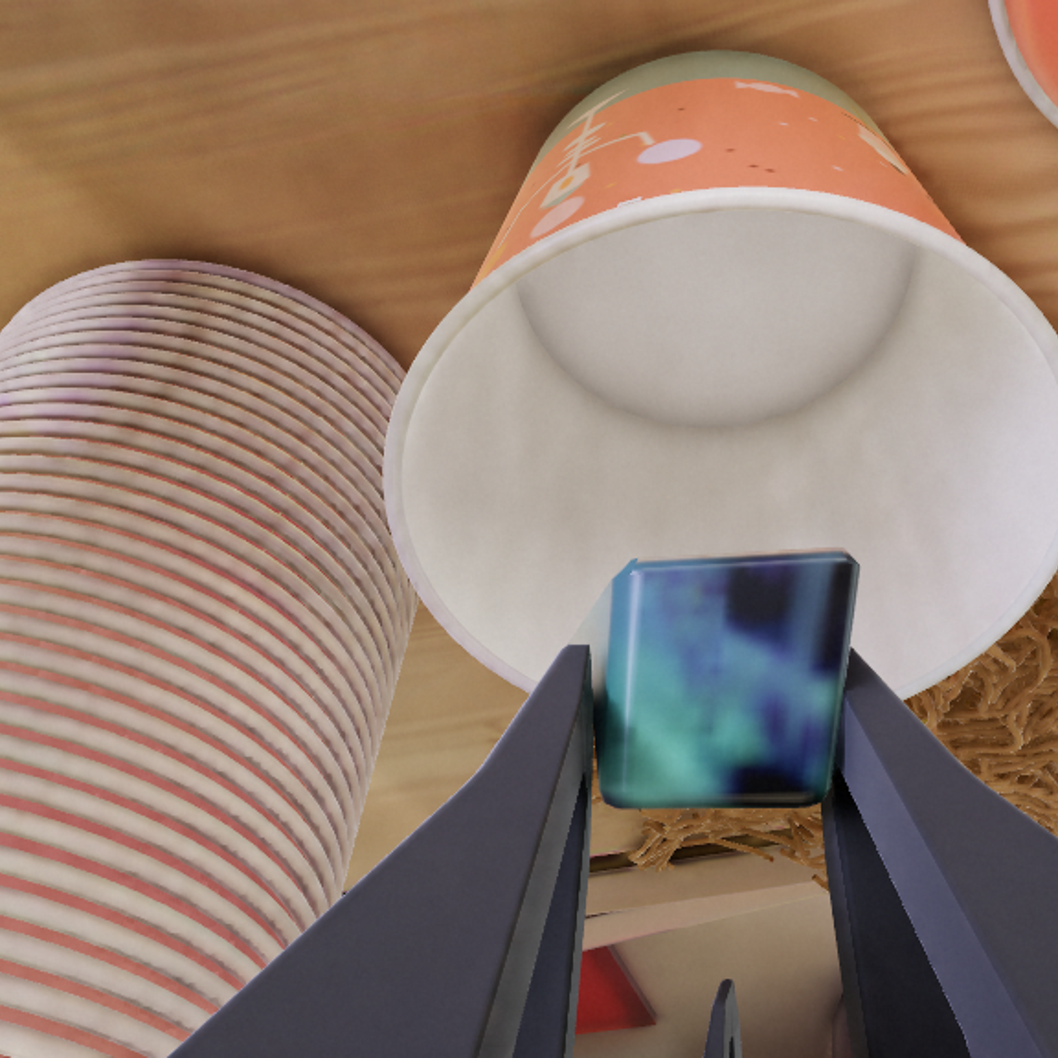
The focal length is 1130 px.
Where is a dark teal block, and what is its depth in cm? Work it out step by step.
Position in the image: (724, 651)
Edges: (713, 553), (716, 807)
Size in pixels = √((716 - 713)² + (807 - 553)²) = 254 px
Physical size ≈ 2.7 cm
Depth = focal length × physical size / size in pixels = 1130 × 2.7 / 254 = 12.0 cm
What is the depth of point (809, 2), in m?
0.319
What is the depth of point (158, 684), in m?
0.259
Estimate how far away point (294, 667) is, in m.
0.290
